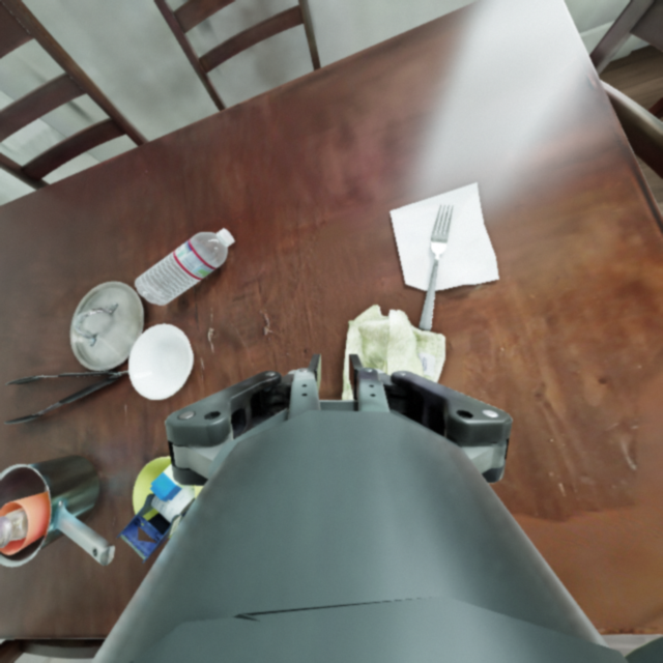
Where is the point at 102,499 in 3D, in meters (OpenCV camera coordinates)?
(-0.445, 0.327, 0.449)

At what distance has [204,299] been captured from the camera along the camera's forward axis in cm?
46.2

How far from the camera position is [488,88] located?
40.5cm

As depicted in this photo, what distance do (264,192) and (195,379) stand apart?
0.396m

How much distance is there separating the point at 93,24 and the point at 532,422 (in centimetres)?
155.2

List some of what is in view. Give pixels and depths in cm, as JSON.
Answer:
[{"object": "metal pot lid", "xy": [115, 308], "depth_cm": 48.7}, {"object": "chair", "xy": [15, 25], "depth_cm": 49.4}, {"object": "white bowl", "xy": [156, 356], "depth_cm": 46.0}, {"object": "clear water bottle", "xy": [207, 248], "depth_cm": 40.8}, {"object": "white paper", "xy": [455, 269], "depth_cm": 37.2}]

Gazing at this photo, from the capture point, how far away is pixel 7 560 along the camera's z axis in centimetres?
37.6

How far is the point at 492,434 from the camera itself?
8.5cm

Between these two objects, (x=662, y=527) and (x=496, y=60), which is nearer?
(x=662, y=527)

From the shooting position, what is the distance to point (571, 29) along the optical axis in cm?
39.1

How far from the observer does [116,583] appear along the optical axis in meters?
0.420

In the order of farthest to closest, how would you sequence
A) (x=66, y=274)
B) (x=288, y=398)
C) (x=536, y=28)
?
(x=66, y=274)
(x=536, y=28)
(x=288, y=398)

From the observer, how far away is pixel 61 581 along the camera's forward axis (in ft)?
1.452

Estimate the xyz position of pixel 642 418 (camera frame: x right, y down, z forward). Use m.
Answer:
(0.412, 0.114, 0.306)

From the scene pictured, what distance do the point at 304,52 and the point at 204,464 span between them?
4.452 feet

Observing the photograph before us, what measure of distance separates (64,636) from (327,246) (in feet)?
2.848

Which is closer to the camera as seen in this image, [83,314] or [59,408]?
[83,314]

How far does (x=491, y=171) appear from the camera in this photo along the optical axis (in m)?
0.386
